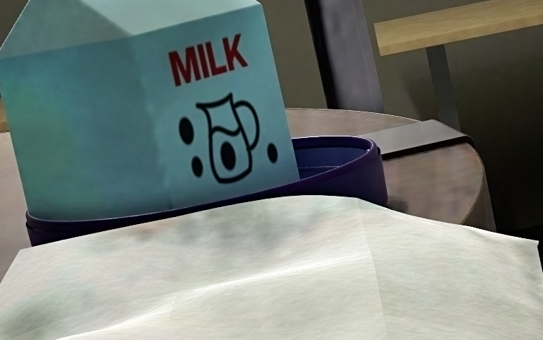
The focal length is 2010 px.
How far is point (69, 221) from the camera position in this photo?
1.588 ft

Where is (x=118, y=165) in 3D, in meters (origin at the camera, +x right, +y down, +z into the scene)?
(-0.037, -0.001, 0.487)

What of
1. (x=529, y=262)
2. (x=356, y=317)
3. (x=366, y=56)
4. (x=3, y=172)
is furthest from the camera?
(x=366, y=56)

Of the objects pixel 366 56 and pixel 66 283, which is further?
pixel 366 56

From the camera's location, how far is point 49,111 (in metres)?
0.498

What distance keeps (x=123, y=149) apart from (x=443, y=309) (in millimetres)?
120

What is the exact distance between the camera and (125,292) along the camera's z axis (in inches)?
16.82

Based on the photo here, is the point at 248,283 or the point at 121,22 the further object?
the point at 121,22

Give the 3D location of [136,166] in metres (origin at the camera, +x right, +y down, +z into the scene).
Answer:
(-0.032, -0.001, 0.484)

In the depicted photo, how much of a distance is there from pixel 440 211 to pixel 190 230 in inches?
2.76

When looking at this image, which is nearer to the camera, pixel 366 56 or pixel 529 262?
pixel 529 262

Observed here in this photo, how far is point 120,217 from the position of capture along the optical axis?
0.476 metres

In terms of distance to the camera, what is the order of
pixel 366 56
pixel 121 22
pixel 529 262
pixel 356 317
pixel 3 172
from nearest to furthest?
1. pixel 356 317
2. pixel 529 262
3. pixel 121 22
4. pixel 3 172
5. pixel 366 56

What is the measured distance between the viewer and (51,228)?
0.489 metres

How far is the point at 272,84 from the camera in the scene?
0.514 m

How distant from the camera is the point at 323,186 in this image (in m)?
0.482

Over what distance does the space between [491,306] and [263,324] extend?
5.0cm

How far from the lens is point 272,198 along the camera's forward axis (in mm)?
464

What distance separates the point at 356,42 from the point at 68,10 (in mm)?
1077

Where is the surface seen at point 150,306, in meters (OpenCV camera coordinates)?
(-0.025, 0.028, 0.418)

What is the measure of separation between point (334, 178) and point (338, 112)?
0.241 metres

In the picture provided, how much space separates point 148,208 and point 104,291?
0.193ft

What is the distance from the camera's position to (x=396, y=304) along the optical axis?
0.390 m
